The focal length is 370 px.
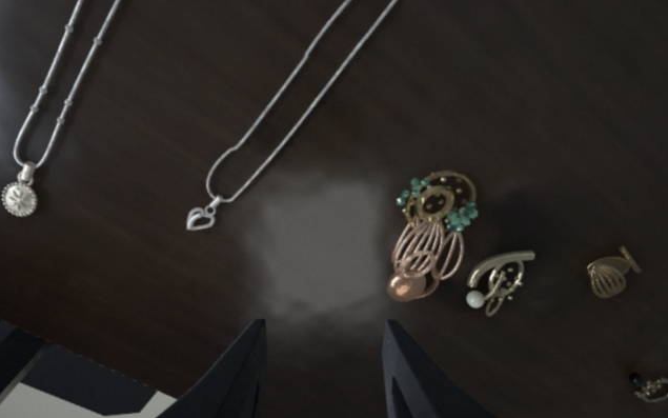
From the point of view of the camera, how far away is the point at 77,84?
0.126m

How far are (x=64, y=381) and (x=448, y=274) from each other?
100.4cm

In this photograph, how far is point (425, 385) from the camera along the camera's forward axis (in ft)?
0.234

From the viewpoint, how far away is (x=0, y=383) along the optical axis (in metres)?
0.529

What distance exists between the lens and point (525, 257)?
15.8 cm

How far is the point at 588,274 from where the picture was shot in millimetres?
164

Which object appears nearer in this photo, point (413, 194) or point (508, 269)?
point (413, 194)

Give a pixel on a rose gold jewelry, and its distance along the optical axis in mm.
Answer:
(396, 291), 157 mm

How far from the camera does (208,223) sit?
0.496ft

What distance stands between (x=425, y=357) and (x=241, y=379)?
0.040 m

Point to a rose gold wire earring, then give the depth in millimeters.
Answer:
[396, 254], 152 millimeters

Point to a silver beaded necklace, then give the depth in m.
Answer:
(21, 191), 0.142 m

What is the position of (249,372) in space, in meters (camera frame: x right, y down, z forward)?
(-0.019, 0.037, 0.084)

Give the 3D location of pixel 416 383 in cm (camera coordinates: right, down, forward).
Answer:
(1.7, 3.5, 7.4)

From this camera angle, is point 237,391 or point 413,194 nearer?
point 237,391

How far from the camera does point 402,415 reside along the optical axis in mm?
91

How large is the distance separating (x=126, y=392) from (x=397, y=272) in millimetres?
942

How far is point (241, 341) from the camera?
89 mm

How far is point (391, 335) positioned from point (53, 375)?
1023 millimetres

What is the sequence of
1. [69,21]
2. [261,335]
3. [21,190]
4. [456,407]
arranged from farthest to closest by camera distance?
[21,190], [69,21], [261,335], [456,407]
